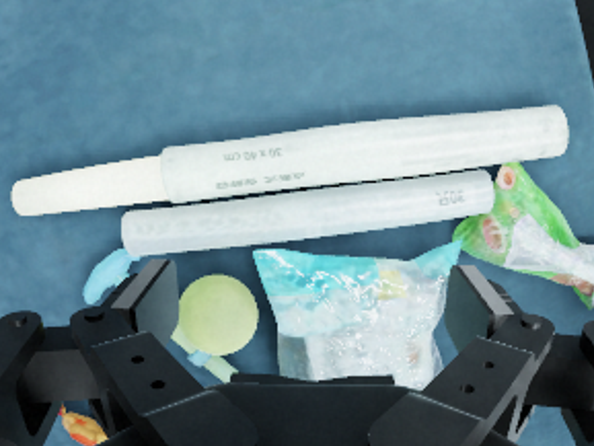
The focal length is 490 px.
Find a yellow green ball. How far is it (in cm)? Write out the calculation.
Pixel: (220, 331)
Opposite edges: (217, 275), (217, 355)
Size in pixels = 355 - 275 = 80 px
Actual size ≈ 6.4 cm
Depth = focal length · actual size / size in pixels = 490 · 6.4 / 80 = 39.2 cm
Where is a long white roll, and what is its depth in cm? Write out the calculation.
Pixel: (270, 167)
Opposite edges: (286, 131), (292, 188)
Size in pixels = √((292 - 286)² + (188 - 131)²) = 57 px
Actual size ≈ 4.4 cm
Depth = focal length · actual size / size in pixels = 490 · 4.4 / 57 = 37.8 cm
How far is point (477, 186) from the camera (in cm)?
37.3
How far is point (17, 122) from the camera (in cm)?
37.5
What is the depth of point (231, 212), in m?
0.372
